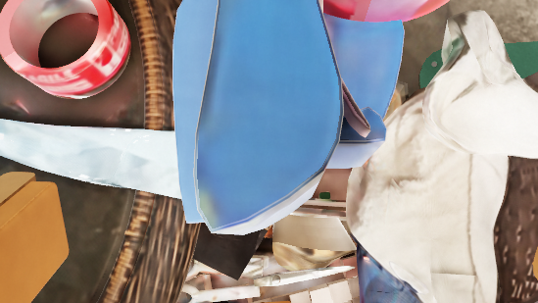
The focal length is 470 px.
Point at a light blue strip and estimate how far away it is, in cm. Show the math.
Location: (96, 147)
Edges: (83, 181), (87, 127)
Apparent span = √((87 − 83)² + (181 − 127)²) = 54 px
Physical span ≈ 4.7 cm
Distance from the camera = focal length × physical span / apparent span = 470 × 4.7 / 54 = 40.9 cm
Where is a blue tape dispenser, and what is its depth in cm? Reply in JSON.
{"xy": [257, 154], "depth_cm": 9.1}
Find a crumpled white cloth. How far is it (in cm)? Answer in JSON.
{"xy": [441, 133], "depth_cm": 50.4}
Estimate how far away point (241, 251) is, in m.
0.564
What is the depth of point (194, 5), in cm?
15.5
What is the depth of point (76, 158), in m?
0.411
